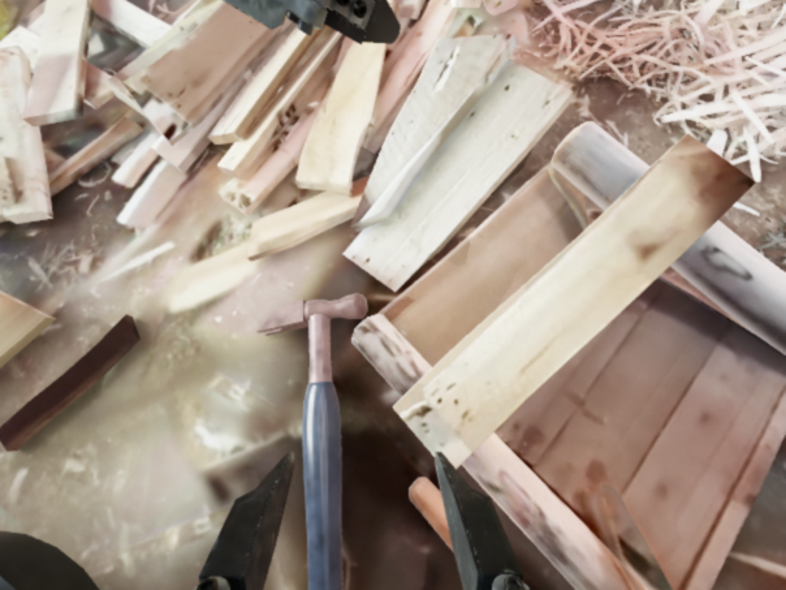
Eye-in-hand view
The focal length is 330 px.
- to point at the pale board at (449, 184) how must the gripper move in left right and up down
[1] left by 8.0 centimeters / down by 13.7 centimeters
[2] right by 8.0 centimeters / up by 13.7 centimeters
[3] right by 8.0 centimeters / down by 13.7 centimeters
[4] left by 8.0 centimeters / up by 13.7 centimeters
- 2
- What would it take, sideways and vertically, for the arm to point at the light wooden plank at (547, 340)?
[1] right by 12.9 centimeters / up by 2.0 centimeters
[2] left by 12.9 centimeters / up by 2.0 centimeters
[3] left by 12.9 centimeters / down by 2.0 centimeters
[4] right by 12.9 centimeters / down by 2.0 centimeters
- 1
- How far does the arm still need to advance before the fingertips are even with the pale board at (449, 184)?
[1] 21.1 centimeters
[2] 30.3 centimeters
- 1
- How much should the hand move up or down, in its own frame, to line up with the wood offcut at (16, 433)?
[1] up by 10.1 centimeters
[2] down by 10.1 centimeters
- 2
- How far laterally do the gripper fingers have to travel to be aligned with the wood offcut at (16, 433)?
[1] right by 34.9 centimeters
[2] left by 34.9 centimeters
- 2
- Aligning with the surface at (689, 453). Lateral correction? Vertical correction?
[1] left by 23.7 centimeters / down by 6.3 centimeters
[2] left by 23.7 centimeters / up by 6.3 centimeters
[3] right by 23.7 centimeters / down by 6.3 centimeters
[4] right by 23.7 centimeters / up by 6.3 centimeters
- 3
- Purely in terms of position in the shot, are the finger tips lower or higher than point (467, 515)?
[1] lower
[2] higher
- 2
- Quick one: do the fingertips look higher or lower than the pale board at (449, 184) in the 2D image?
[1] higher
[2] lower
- 2
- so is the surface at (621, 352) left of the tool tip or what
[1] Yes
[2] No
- 2
